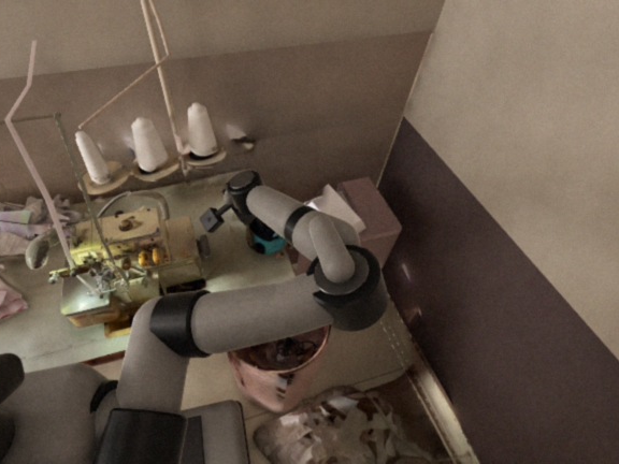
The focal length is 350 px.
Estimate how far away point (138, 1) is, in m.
0.761
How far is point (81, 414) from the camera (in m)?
0.384
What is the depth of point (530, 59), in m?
0.772
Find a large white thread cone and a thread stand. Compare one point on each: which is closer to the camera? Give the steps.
Large white thread cone: pixel (152, 148), depth: about 91.7 cm
Thread stand: pixel (207, 160), depth: about 101.5 cm
Compare the depths: 91.7 < 101.5
Closer to the camera: large white thread cone
